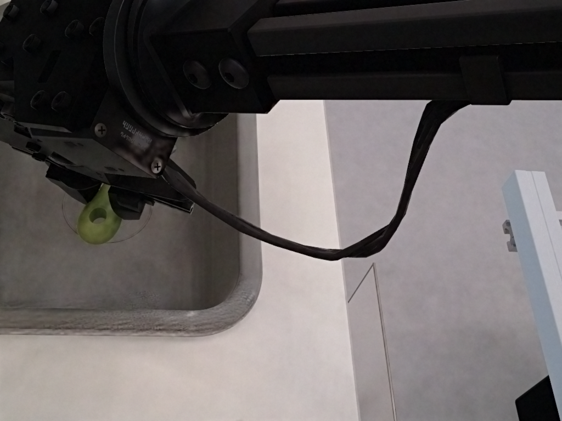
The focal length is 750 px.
Operator: What is the distance between the camera and the point at <490, 207>? I need it in centimeters. Just the number.
Robot: 136.0
Operator: Find the distance between the point at <199, 117> and the camera. I need it in centimeters. Just the number.
Robot: 21.2
Operator: Between the point at <419, 195> and the point at <521, 284>, what's the distance? I need it in centimeters. Just the number.
Robot: 23.4
